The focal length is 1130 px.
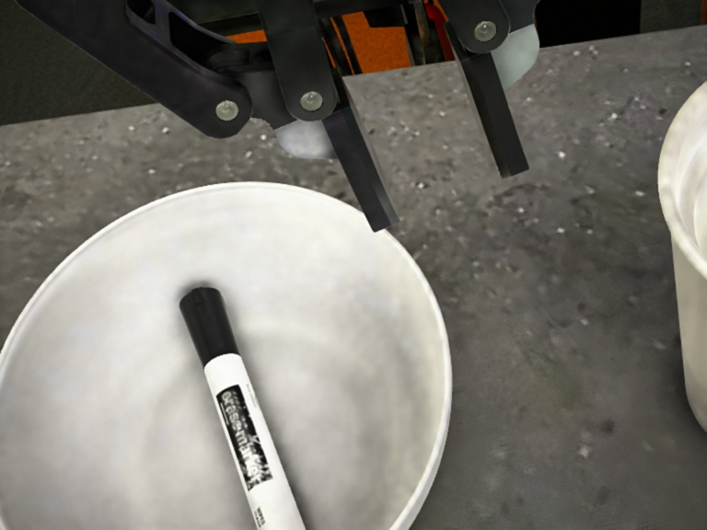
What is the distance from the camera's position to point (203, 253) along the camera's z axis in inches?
18.33

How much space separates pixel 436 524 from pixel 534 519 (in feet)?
0.120

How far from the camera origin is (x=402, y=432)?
0.434m

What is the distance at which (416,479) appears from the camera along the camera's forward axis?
41.6 cm

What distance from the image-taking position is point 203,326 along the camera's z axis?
45.2 cm

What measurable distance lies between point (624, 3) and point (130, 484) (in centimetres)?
57.7

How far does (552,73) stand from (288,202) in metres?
0.152

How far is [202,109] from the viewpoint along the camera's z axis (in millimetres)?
255

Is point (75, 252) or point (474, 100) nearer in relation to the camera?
point (474, 100)

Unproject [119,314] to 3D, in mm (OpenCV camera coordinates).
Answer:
(-96, 20, 465)

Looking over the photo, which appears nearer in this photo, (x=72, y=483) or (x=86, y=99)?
(x=72, y=483)

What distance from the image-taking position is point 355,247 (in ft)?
1.439

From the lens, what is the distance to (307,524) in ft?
1.408

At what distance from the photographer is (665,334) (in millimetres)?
445

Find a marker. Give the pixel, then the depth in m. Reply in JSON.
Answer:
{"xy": [272, 513], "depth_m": 0.410}

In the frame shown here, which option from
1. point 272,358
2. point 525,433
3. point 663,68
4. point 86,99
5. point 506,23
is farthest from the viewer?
point 86,99

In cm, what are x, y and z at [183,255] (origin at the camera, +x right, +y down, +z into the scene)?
(-6.9, -0.4, 46.4)

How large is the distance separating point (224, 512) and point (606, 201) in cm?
20.2
